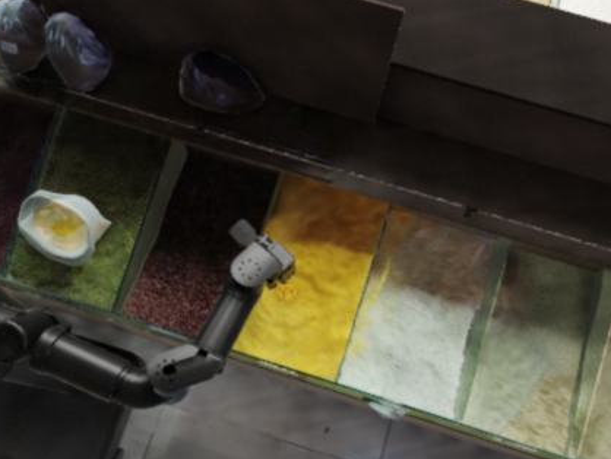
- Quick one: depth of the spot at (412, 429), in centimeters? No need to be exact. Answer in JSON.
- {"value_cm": 230}
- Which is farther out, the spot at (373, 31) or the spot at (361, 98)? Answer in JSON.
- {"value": "spot at (361, 98)"}
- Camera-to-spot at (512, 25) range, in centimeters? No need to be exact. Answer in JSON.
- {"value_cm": 142}
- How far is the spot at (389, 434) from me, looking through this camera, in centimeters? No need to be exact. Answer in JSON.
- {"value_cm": 230}
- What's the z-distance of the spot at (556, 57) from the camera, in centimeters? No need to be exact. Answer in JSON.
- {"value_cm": 140}
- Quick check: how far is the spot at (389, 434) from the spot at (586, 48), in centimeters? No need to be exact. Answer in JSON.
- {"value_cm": 147}
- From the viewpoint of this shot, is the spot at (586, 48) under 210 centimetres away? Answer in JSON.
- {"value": true}
